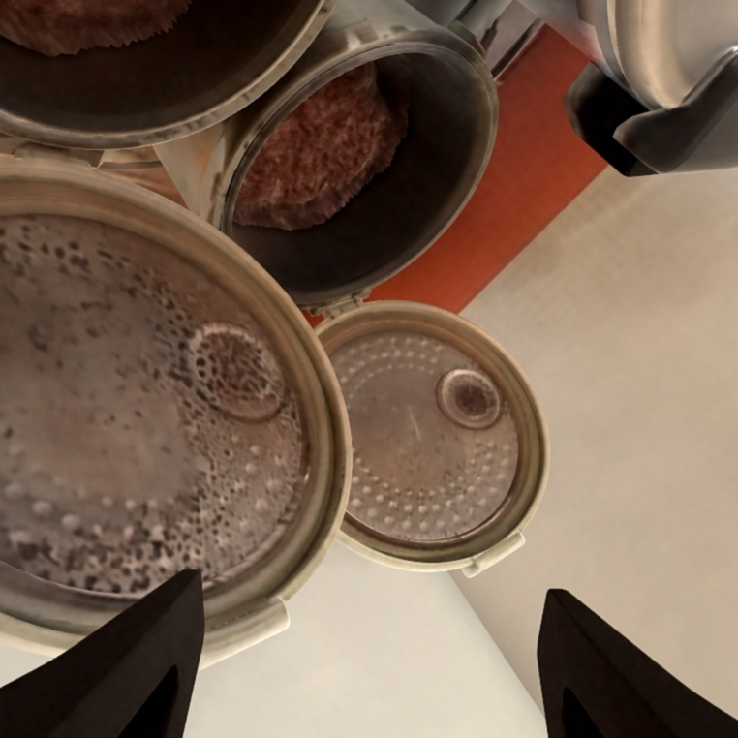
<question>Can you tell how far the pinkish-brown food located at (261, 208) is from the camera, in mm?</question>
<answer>About 627 mm from the camera.</answer>
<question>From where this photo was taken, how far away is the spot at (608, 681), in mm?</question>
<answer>81 mm.</answer>
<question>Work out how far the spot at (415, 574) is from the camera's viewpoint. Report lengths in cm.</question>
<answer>Roughly 74.8 cm from the viewpoint.</answer>
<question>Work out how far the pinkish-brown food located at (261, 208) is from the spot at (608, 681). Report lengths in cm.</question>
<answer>Somewhere around 59.1 cm.</answer>
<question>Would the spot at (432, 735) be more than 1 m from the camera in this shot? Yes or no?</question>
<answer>No</answer>
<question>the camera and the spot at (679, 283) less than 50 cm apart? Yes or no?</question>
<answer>No</answer>
